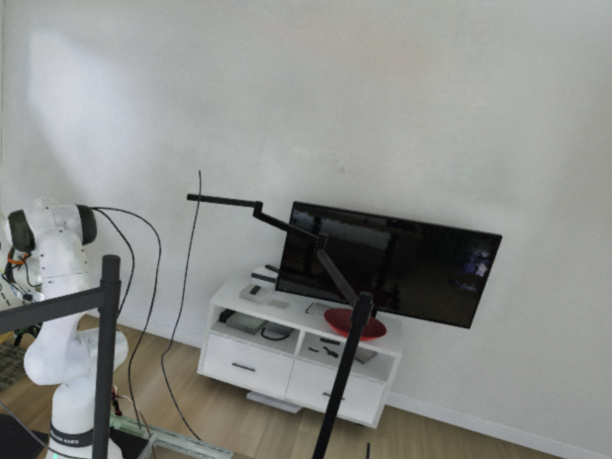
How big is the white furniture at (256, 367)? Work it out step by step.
Actual size ~ 50.2 cm
Endpoints: (205, 352), (289, 377)
Size in pixels = sqrt((289 - 205)**2 + (377 - 352)**2) = 88 px
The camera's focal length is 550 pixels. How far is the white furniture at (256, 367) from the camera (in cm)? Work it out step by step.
Distance = focal length * actual size / size in pixels = 550 * 50.2 / 88 = 313.8 cm
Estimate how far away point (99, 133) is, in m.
3.429
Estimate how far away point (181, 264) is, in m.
3.591
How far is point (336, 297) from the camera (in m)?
3.199
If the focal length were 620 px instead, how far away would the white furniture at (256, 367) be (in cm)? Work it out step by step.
Distance = focal length * actual size / size in pixels = 620 * 50.2 / 88 = 353.7 cm
